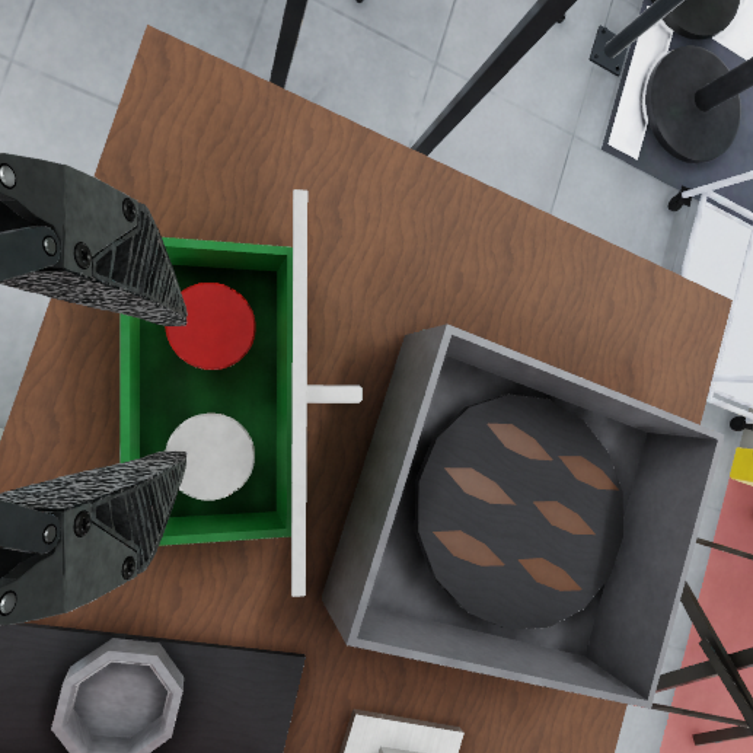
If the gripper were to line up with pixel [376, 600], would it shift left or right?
Right for pixel [376, 600].
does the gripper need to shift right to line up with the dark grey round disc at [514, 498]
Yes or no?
Yes
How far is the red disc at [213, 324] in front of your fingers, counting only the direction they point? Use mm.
Around 51mm forward.
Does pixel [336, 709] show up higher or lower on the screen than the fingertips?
Pixel [336, 709] is lower in the image.
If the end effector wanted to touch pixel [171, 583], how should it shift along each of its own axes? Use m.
The TCP reaches pixel [171, 583] after a tool-frame translation of 0.043m to the left, 0.101m down and 0.077m forward.
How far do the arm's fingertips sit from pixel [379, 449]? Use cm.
It measures 12.5cm.
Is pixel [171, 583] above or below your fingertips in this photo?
In the photo, pixel [171, 583] is below the fingertips.
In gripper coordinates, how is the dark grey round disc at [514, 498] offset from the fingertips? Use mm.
Go 138mm to the right, 64mm down and 136mm forward.
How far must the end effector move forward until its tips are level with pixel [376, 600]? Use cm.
11.5cm or so.
